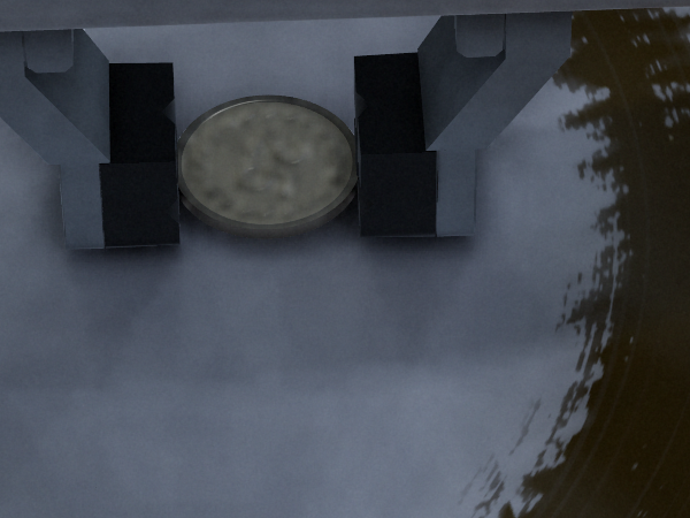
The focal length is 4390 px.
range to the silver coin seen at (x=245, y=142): 0.563 m.
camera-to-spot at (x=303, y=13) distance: 0.511 m.
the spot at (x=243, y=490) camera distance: 0.523 m.
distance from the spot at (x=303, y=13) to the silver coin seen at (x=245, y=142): 0.055 m.
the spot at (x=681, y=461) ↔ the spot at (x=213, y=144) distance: 0.083 m.
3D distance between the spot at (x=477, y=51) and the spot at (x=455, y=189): 0.025 m.
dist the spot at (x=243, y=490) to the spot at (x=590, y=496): 0.042 m.
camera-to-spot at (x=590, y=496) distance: 0.516 m.
